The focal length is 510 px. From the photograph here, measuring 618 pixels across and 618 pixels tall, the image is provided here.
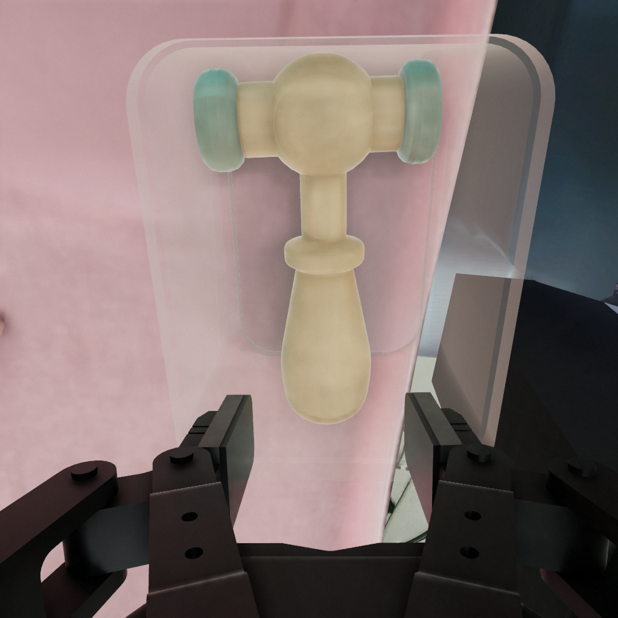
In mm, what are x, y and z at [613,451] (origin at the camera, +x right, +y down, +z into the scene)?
(180, 84, 302)

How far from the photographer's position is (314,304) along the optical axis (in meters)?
0.172

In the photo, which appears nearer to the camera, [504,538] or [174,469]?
[504,538]

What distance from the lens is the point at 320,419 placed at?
186mm

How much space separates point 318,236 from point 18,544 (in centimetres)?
11.6

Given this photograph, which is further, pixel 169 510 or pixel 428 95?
pixel 428 95

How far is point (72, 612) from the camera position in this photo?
0.093 meters

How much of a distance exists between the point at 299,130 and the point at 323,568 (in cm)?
11.3

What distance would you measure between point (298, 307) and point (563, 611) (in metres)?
0.261

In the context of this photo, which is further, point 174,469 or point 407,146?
point 407,146

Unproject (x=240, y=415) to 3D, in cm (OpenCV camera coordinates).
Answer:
(-1.8, 2.8, 13.4)

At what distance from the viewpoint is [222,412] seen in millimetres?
136

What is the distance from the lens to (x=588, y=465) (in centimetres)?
9.9

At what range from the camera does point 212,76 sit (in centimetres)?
14.8

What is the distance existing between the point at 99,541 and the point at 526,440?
32.7 cm

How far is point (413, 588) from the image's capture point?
6.0 cm

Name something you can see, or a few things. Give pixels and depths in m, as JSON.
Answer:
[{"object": "beige toy hammer", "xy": [322, 356], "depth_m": 0.175}]

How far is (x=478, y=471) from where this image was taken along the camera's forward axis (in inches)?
3.97
